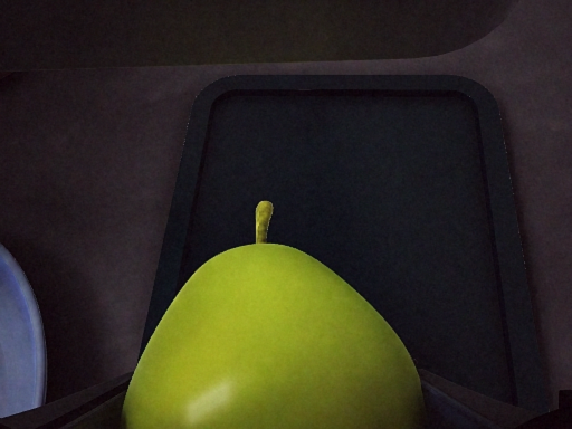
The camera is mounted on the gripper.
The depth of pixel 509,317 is 0.221 m.
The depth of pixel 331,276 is 0.136 m.
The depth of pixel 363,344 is 0.117 m.
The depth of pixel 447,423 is 0.115 m.
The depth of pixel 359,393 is 0.111 m.
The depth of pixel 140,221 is 0.269 m.
